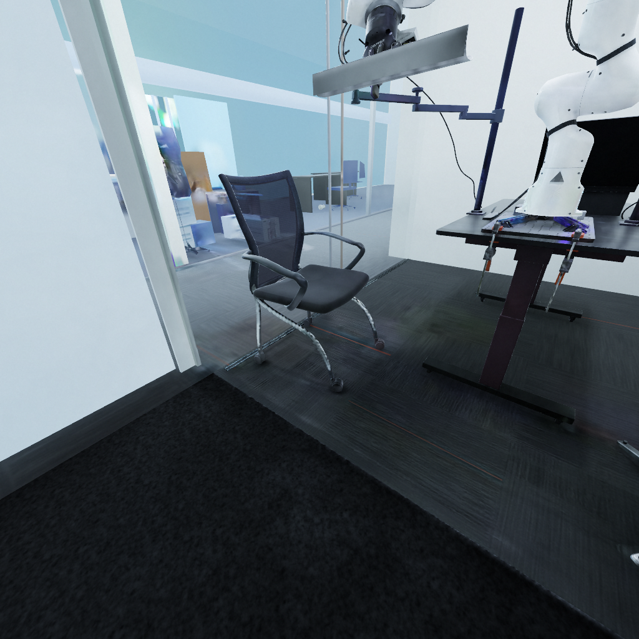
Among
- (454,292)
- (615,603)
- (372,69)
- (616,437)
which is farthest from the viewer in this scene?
(454,292)

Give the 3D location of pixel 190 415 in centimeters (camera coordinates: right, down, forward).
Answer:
(-55.5, 41.5, 122.8)

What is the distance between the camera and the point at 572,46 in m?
0.791

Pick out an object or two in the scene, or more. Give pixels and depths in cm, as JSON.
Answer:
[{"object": "light grey trough", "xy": [432, 52], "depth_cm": 46.9}, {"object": "black desk", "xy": [608, 219], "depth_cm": 114.1}, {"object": "mesh back chair", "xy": [279, 281], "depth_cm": 147.4}]

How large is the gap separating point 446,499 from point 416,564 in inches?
8.43

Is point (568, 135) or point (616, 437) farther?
point (616, 437)

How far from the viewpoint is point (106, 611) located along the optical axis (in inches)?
27.10

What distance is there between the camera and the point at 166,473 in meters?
0.999

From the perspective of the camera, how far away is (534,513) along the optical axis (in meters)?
0.847

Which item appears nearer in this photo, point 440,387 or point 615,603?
point 615,603

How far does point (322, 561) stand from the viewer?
76.3cm

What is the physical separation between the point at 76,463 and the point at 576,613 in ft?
5.061

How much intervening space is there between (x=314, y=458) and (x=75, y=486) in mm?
812

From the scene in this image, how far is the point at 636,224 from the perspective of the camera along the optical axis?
3.351ft

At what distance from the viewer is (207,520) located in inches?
33.91

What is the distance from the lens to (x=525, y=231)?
0.944 metres

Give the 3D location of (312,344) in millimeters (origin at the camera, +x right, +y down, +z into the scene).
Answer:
(-42, 146, 1685)

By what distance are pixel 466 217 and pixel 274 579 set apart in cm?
147.9
